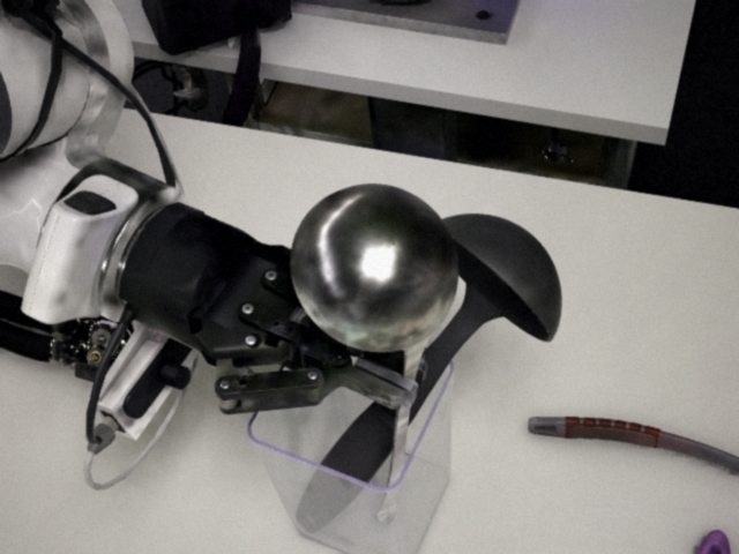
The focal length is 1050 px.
<question>Camera-wise, the black ladle located at column 492, row 283 or the silver ladle located at column 381, row 309, which is closer?</question>
<answer>the silver ladle</answer>
<question>I'm trying to tell which is farther from the camera, the point at column 611, row 79 or the point at column 155, row 236.</question>
<answer>the point at column 611, row 79</answer>
<question>How far apart, point to point, are the black ladle located at column 492, row 283 and the silver ladle located at column 381, row 309?</question>
<answer>15.2 centimeters</answer>
<question>How much distance separates the camera from the point at column 427, row 229?</question>
<answer>52.7 centimeters</answer>
